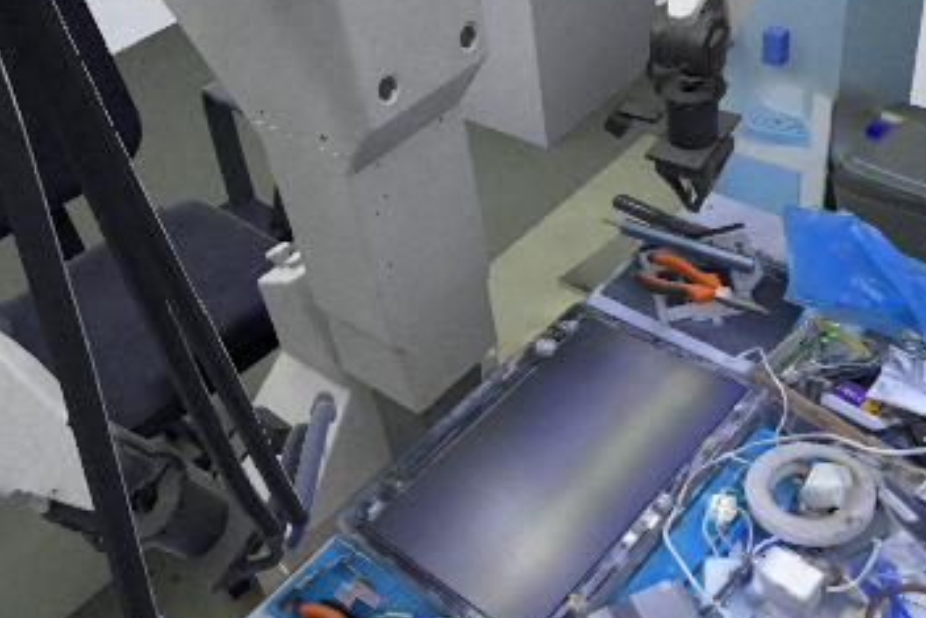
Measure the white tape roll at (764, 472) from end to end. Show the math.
True size ~ 11.7 cm
Edges: (744, 494), (875, 494)
Size in the image = 875 - 744 = 131 px
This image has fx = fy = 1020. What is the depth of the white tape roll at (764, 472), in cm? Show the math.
Depth = focal length * true size / size in the image = 1020 * 11.7 / 131 = 91.1 cm
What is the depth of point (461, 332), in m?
1.350
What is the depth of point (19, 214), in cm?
30.3
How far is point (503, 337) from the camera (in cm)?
231.1
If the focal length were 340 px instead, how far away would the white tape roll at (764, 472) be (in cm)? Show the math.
Depth = focal length * true size / size in the image = 340 * 11.7 / 131 = 30.4 cm
